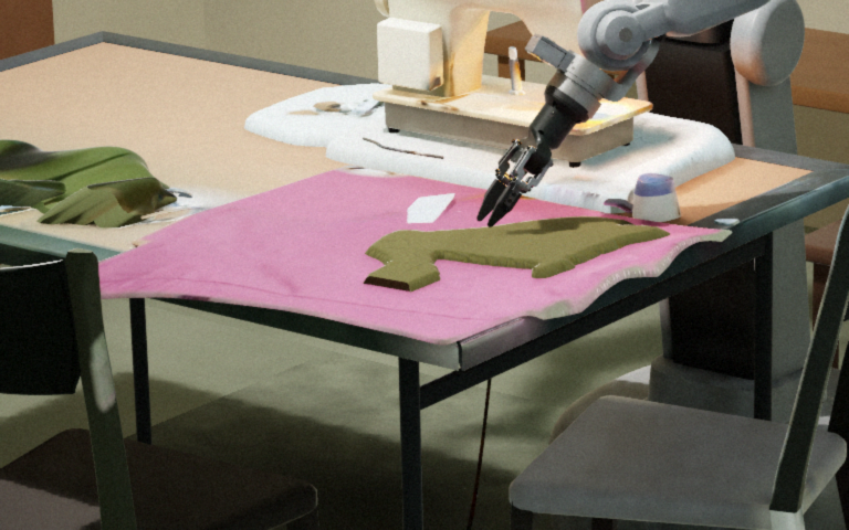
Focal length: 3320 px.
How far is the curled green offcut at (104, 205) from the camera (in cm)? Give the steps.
Real size ≈ 18.8 cm
Endpoints: (45, 213), (176, 196)
Size in the image = √((176 − 45)² + (213 − 196)²) = 132 px
Depth = focal length × real size ÷ size in the image = 3320 × 18.8 ÷ 132 = 472.8 cm
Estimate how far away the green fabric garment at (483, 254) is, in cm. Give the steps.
Real size ≈ 35.0 cm
Endpoints: (382, 262), (642, 242)
Size in the image = √((642 − 382)² + (262 − 242)²) = 261 px
Depth = focal length × real size ÷ size in the image = 3320 × 35.0 ÷ 261 = 445.2 cm
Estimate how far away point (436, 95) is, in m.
4.768
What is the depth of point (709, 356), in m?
5.146
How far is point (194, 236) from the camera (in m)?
4.424
